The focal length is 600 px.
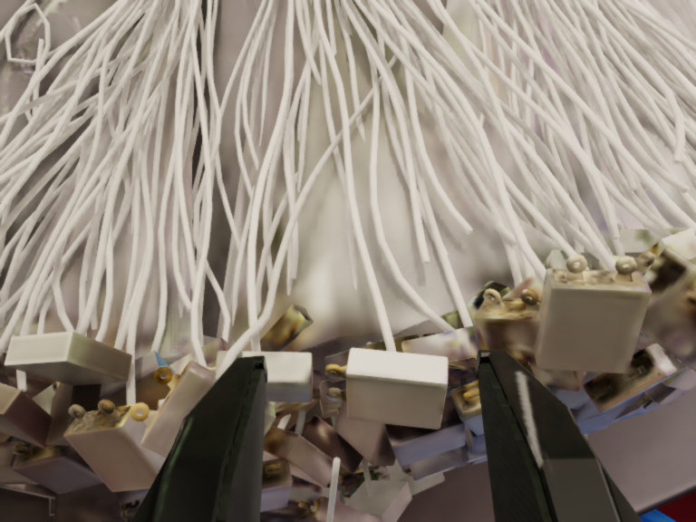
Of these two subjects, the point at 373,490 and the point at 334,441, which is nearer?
the point at 334,441

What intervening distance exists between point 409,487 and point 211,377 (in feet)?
0.565

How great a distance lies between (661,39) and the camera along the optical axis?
434mm

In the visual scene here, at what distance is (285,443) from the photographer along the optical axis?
22.6 cm

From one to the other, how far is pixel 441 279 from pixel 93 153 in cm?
17.2

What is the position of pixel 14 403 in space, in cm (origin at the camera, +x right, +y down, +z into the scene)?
(-11.9, 5.1, 21.3)

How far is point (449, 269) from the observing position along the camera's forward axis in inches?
9.00

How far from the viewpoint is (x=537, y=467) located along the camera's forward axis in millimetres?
72

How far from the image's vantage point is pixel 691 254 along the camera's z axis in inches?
8.01

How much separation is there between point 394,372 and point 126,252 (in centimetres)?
19.9

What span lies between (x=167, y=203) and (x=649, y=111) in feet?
0.888

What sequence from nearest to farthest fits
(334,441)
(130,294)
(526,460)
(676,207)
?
(526,460)
(676,207)
(334,441)
(130,294)

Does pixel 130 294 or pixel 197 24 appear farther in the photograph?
pixel 197 24

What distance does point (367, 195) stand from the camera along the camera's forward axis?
0.272 metres

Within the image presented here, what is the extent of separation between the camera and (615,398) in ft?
0.618

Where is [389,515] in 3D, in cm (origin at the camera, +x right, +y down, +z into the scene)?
(2.0, 12.2, 28.8)

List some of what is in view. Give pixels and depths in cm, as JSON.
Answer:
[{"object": "wired component", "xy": [178, 408], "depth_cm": 17.3}]

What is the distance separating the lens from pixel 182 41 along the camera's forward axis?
0.381 meters
